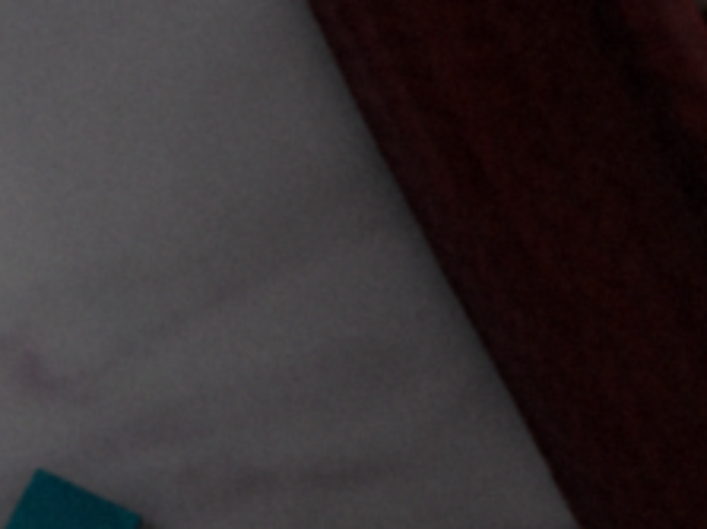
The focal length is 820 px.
farther object (pixel [359, 207] | pixel [477, 80]): Pixel [359, 207].
distance camera to pixel [277, 39]: 36 centimeters.
pixel [172, 58] distance to camera: 35 centimeters.
d(pixel [172, 58], pixel [385, 261]): 13 centimeters.
